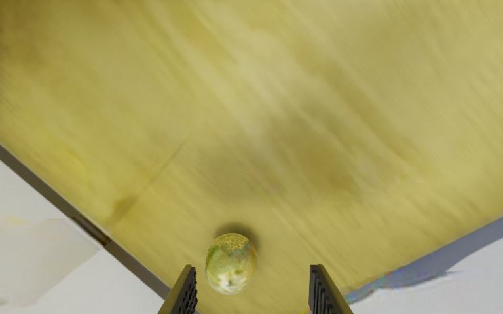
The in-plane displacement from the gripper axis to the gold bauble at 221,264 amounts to 27 mm to the left and 25 mm down.
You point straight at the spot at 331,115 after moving 63 mm to the right and 97 mm up.
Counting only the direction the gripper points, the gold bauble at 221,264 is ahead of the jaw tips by 49 mm.
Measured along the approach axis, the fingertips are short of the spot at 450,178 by 59 mm.
